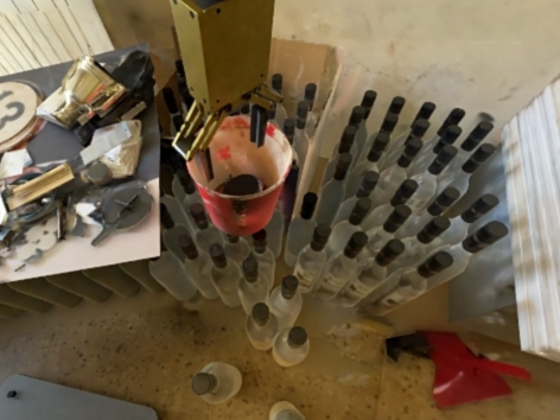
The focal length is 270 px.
Along the camera's viewing axis, the surface at column 78, row 201 is 19.7 in out.
Checking the surface at column 224, row 18 against the surface at column 37, row 396, the farther from the camera turns out to be the surface at column 37, row 396.
The camera's distance to the surface at column 383, row 197 is greater than its distance to the surface at column 153, row 259 by 9.4 in.
The depth of the surface at column 123, row 207 is 19.1 in.
The range from the camera to the surface at column 370, row 188 is 24.1 in.
The distance from the surface at column 153, row 259 to the surface at column 224, row 18 is 19.0 in.
